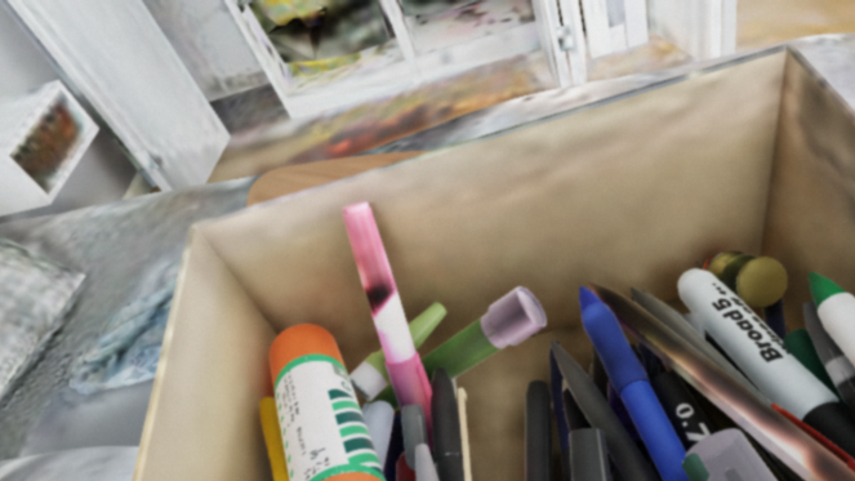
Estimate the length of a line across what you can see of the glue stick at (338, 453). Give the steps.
True size ≈ 2.5 cm
Endpoints: (286, 463), (373, 447)
Apparent size = √((373 − 286)² + (463 − 447)²) = 88 px
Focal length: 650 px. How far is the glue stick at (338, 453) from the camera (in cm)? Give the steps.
Distance from the camera = focal length × true size ÷ apparent size = 650 × 2.5 ÷ 88 = 18.5 cm
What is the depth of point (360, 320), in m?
0.260
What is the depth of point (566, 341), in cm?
27.3
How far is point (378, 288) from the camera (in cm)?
21.5
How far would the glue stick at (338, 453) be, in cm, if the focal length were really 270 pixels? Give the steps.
Distance from the camera = focal length × true size ÷ apparent size = 270 × 2.5 ÷ 88 = 7.7 cm
